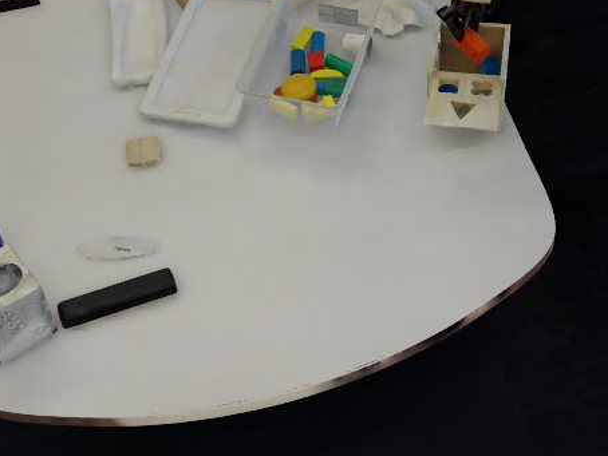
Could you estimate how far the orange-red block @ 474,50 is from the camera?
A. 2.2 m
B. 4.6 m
A. 2.2 m
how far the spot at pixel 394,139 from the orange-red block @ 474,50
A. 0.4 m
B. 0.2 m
B. 0.2 m
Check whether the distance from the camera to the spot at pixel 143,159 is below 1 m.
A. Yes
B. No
B. No
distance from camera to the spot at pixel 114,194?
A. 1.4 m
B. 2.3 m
B. 2.3 m
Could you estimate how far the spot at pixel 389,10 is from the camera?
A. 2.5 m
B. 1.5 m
A. 2.5 m
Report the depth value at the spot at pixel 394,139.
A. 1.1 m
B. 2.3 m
B. 2.3 m
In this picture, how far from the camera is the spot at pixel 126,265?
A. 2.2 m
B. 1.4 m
A. 2.2 m
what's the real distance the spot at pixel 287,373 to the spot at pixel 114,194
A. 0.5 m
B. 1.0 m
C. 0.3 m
A. 0.5 m
